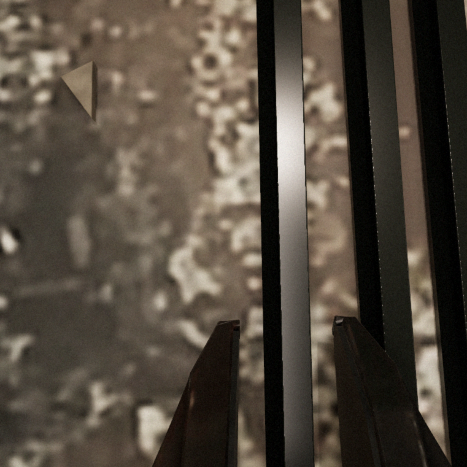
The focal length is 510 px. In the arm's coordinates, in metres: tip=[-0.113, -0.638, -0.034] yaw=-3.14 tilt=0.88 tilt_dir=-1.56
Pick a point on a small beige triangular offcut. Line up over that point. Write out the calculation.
Small beige triangular offcut: pixel (79, 87)
Spot straight below the gripper: (286, 315)
Error right in the image ≈ -0.060 m
Error up in the image ≈ 0.065 m
Image right, in the arm's axes = (cos(yaw), sin(yaw)) = (cos(-3.14), sin(-3.14)) = (-1.000, -0.002)
Image up, in the arm's axes = (-sin(yaw), cos(yaw)) = (0.002, -1.000)
Move = error right × image right + error up × image up = -0.060 × (-1.000, -0.002) + 0.065 × (0.002, -1.000) = (0.060, -0.065) m
Target = tip + move = (-0.113, -0.638) + (0.060, -0.065) = (-0.053, -0.703) m
Length of the move = √(0.060² + (-0.065)²) = 0.088 m
Lined up already (within 0.02 m)? 0.088 ≥ 0.02, so no
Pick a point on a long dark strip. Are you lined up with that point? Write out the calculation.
Long dark strip: pixel (275, 61)
Spot straight below the gripper: (286, 315)
Error right in the image ≈ -0.003 m
Error up in the image ≈ 0.070 m
Image right, in the arm's axes = (cos(yaw), sin(yaw)) = (cos(-3.14), sin(-3.14)) = (-1.000, -0.002)
Image up, in the arm's axes = (-sin(yaw), cos(yaw)) = (0.002, -1.000)
Move = error right × image right + error up × image up = -0.003 × (-1.000, -0.002) + 0.070 × (0.002, -1.000) = (0.003, -0.070) m
Target = tip + move = (-0.113, -0.638) + (0.003, -0.070) = (-0.110, -0.708) m
Length of the move = √(0.003² + (-0.070)²) = 0.070 m
Lined up (within 0.02 m)? 0.070 ≥ 0.02, so no
